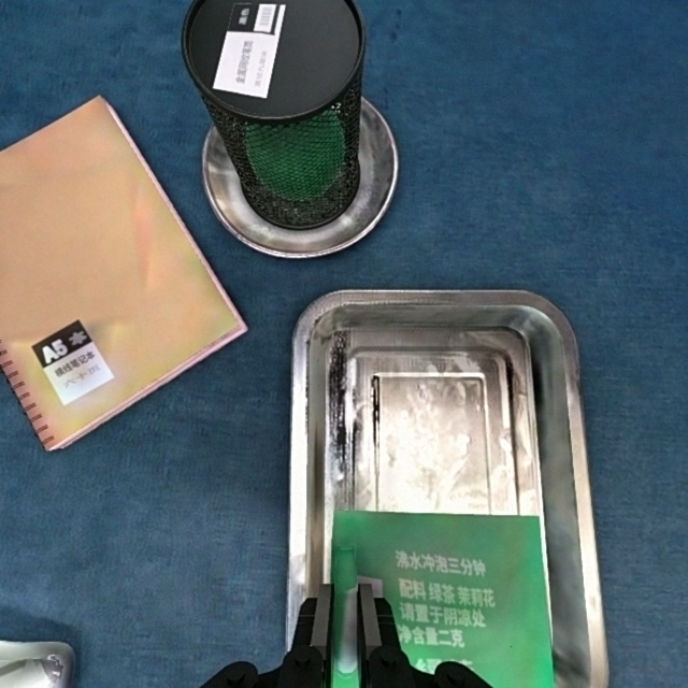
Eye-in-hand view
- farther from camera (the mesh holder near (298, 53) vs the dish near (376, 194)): dish
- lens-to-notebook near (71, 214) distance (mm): 225
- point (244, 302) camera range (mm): 230
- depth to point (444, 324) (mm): 227
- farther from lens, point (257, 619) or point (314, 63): point (257, 619)
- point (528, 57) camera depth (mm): 259
